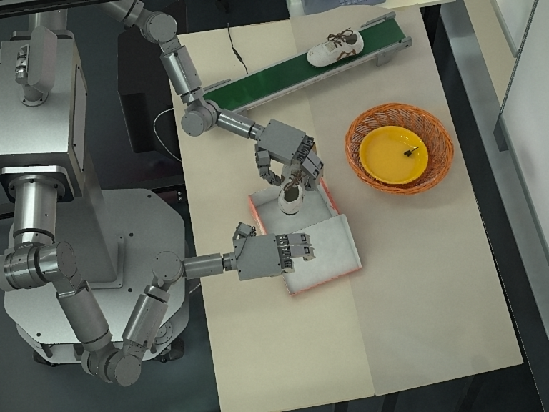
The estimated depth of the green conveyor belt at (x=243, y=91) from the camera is 3.34 metres.
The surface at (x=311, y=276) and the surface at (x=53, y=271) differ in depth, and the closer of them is the surface at (x=53, y=271).
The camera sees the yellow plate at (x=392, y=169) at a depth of 3.28 metres.
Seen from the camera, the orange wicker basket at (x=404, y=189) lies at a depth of 3.23 metres.
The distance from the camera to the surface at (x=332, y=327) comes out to 3.08 metres.
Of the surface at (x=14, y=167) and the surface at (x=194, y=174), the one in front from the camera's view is the surface at (x=14, y=167).
